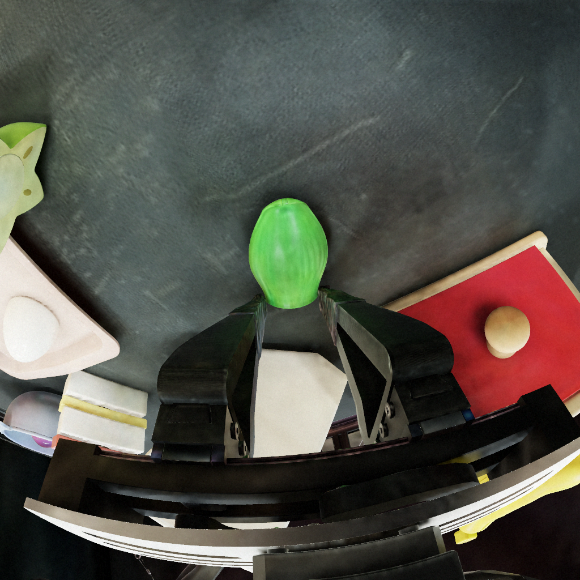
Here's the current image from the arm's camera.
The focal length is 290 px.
How much further away from here is the white yellow toy food at (136, 420) than the green toy vegetable at (278, 271) in centimetres? No need to be exact. Tell me briefly.

Looks like 9 centimeters.

What distance separates the green toy vegetable at (278, 271) from the white yellow toy food at (136, 420) in centimetres? No need to be exact. Tell me briefly.

About 19 centimeters.

How far from the camera would you say the spot at (176, 286) is in centimetres? No need to be exact. Tell me briefly.

I'd estimate 14 centimeters.

Is the spot at (64, 329) nearer to the camera than the white egg at (25, 324), or the other way round? Tell me briefly.

That would be the white egg at (25, 324).

Now find how far the spot at (89, 357) is from the white egg at (25, 324). Report lengths in centimetres. No need to be exact. Tell me briefly.

I'd say 5 centimeters.

how far away is the spot at (197, 365) from the camera in this shot
Report lengths in centimetres. No need to be exact. Tell me briefly.

Looks like 8 centimeters.

